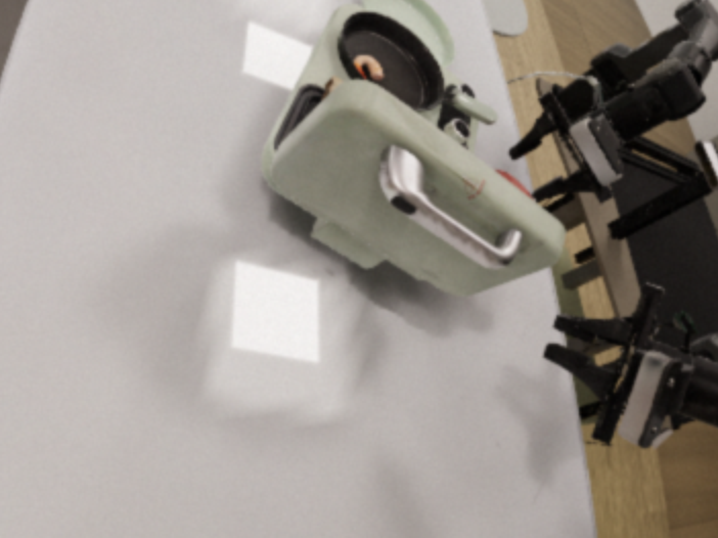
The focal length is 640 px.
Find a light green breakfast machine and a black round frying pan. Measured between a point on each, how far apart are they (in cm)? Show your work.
Light green breakfast machine: at (375, 213), depth ≈ 57.8 cm
Black round frying pan: at (381, 31), depth ≈ 83.0 cm
Offset across the image ≈ 29.1 cm
Depth offset = 83.0 - 57.8 = 25.2 cm
Distance = √(offset across the image² + depth offset²) = √(29.1² + 25.2²) = 38.5 cm
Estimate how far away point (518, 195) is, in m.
0.535
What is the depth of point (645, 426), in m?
0.487
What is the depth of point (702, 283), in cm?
138.9
